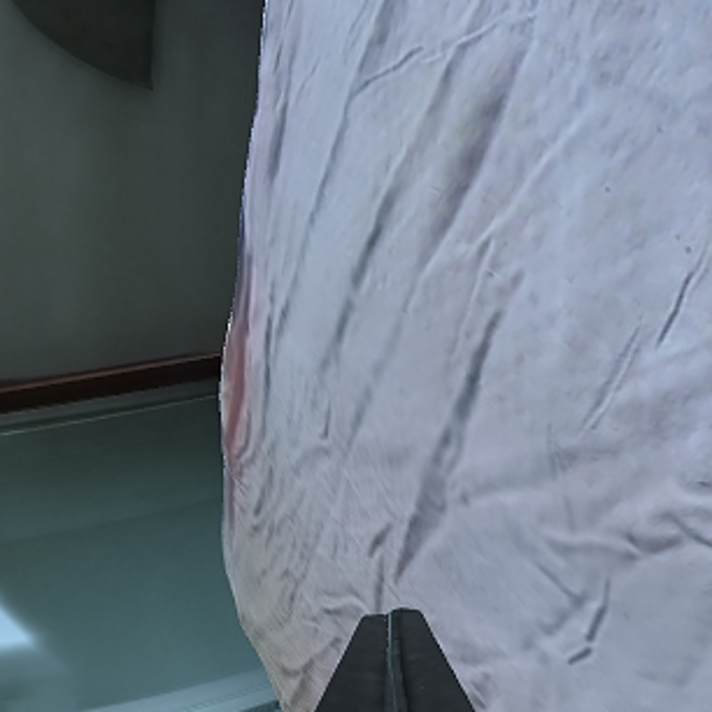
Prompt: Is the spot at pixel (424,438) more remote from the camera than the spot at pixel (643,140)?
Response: Yes

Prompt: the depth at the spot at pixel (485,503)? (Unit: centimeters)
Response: 22.3

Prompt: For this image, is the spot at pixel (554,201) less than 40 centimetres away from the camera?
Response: Yes

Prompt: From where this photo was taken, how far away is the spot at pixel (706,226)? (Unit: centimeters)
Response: 12.1

